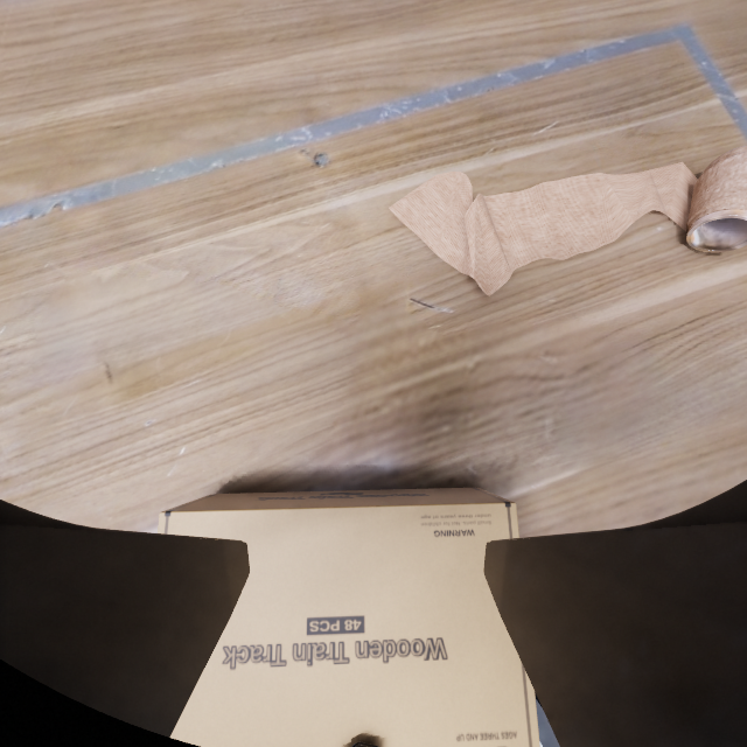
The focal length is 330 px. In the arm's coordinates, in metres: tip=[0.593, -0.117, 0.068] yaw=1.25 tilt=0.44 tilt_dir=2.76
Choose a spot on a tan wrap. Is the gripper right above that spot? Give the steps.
Tan wrap: pixel (570, 224)
Where the gripper would land: (365, 488)
Offset right in the image: about 0.185 m
Offset up in the image: about 0.227 m
Image right, in the arm's axes = (cos(yaw), sin(yaw)) = (cos(1.25), sin(1.25)) = (0.315, 0.949)
Image up, in the arm's axes = (-sin(yaw), cos(yaw)) = (-0.949, 0.315)
Move = offset right * image right + offset up * image up = 0.185 * (0.315, 0.949) + 0.227 * (-0.949, 0.315) = (-0.157, 0.247) m
New position = tip + move = (0.593, -0.117) + (-0.157, 0.247) = (0.436, 0.130) m
Distance to move = sqrt((-0.157)^2 + 0.247^2) = 0.293 m
Lined up (within 0.02 m)? 0.293 >= 0.02, so no
